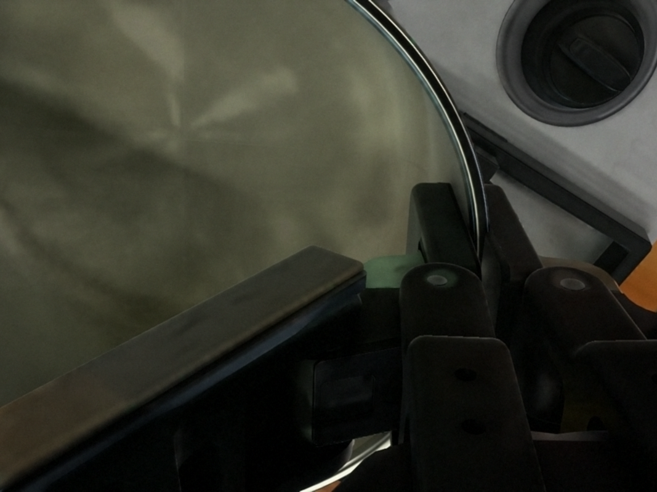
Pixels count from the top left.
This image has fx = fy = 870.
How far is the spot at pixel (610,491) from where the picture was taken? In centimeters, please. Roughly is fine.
Approximately 9 cm.
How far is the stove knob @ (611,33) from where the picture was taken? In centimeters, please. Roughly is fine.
Approximately 25 cm.
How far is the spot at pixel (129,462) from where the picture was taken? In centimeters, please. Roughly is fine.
Approximately 9 cm.
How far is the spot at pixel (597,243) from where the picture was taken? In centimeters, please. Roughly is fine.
Approximately 30 cm.
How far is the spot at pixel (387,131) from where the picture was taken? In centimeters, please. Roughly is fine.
Approximately 20 cm.
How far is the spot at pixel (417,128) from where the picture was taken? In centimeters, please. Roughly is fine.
Approximately 20 cm.
